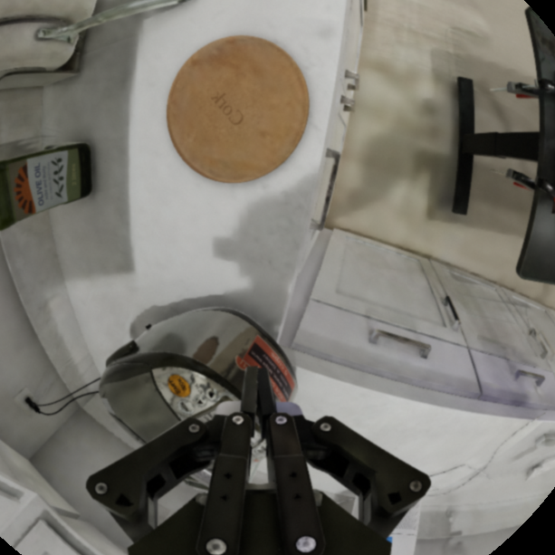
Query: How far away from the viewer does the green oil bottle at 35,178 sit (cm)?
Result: 24.6 centimetres
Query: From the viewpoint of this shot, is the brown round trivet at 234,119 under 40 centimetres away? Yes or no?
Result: Yes
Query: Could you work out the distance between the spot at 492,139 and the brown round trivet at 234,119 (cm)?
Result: 83.7 centimetres
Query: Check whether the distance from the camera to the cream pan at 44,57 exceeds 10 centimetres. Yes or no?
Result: Yes
